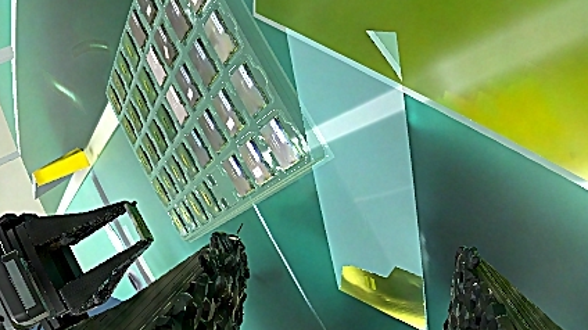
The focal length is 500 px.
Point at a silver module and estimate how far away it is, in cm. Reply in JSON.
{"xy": [284, 155], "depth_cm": 30.5}
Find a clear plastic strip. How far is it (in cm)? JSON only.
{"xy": [351, 194], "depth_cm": 28.8}
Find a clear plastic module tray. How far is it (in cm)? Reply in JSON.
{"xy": [221, 189], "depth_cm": 40.3}
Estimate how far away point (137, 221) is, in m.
0.327
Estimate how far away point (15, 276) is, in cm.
22.6
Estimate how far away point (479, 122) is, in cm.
20.9
